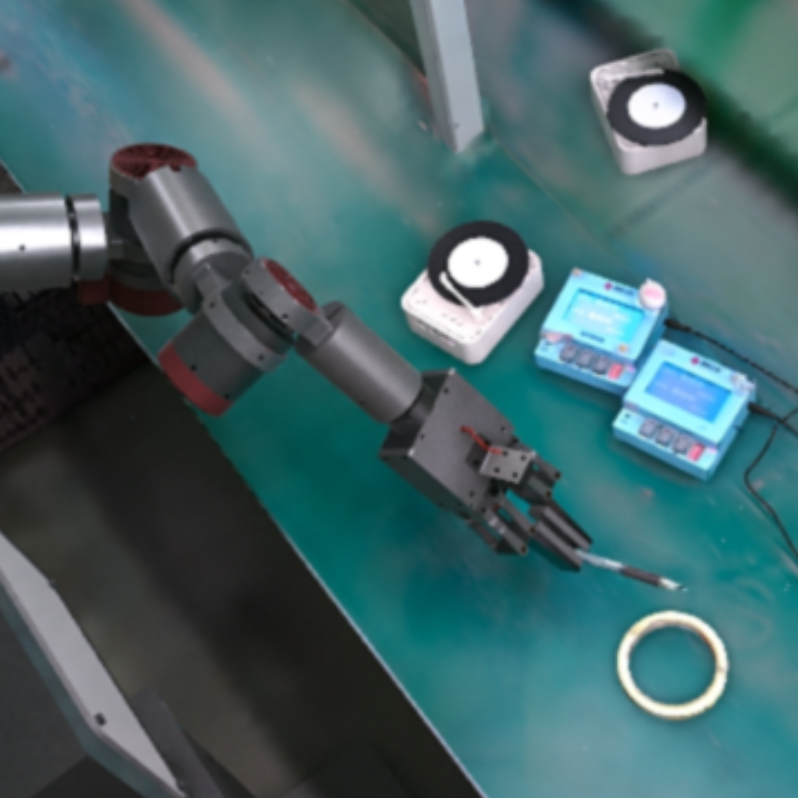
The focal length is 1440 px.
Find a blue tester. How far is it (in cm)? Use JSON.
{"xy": [689, 431], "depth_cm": 133.6}
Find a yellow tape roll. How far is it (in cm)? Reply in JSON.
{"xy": [716, 689], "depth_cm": 124.8}
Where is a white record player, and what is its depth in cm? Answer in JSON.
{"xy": [640, 101], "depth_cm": 155.1}
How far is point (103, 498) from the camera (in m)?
2.284
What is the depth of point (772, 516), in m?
1.331
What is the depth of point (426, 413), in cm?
109.7
